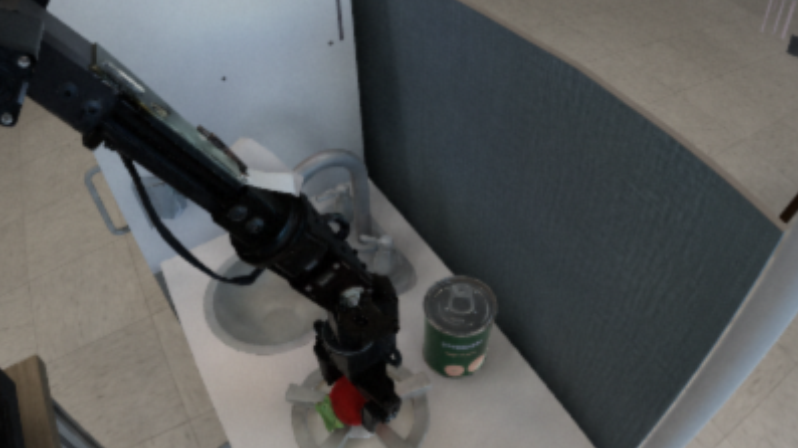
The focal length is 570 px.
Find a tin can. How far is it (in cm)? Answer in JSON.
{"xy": [453, 342], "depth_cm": 50.3}
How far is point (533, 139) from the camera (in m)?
0.42
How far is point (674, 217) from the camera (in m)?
0.31
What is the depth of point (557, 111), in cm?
37.9
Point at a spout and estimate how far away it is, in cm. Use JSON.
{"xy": [360, 217], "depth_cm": 61.6}
